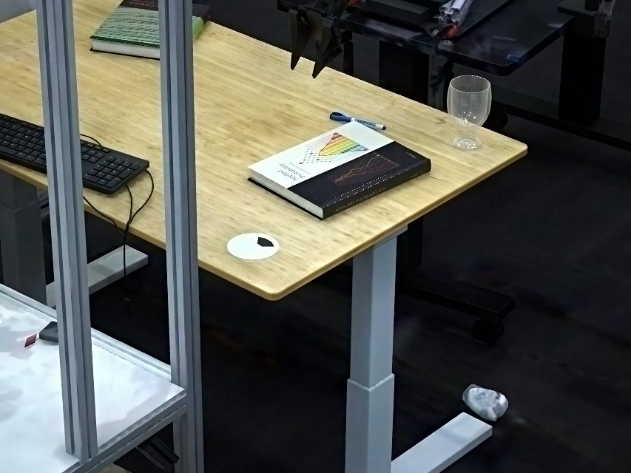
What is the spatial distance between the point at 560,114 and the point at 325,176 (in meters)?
1.70

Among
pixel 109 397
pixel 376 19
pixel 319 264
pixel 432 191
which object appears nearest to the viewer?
pixel 109 397

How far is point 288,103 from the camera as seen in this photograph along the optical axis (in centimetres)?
411.4

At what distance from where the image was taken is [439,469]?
4.22 meters

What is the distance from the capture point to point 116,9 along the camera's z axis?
4431 millimetres

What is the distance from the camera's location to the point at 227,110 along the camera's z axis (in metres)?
4.09

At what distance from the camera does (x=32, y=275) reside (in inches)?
182.76

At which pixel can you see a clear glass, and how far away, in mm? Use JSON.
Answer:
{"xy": [470, 114], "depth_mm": 3885}

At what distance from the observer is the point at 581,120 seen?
5.32 metres

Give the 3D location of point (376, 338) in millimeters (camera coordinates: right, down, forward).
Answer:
(118, 199, 3889)

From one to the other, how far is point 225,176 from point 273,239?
25.7 centimetres

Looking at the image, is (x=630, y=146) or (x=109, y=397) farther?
(x=630, y=146)

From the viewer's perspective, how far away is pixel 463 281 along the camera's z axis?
469.5 cm

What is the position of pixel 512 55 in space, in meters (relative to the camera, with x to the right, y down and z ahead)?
(0.416, -0.384, 4.235)

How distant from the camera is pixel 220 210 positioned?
373.2 centimetres

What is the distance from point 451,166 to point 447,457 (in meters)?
0.69

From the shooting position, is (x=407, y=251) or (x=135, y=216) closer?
(x=135, y=216)

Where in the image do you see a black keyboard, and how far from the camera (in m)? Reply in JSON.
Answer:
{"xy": [2, 131], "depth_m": 3.945}

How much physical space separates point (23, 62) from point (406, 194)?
3.191ft
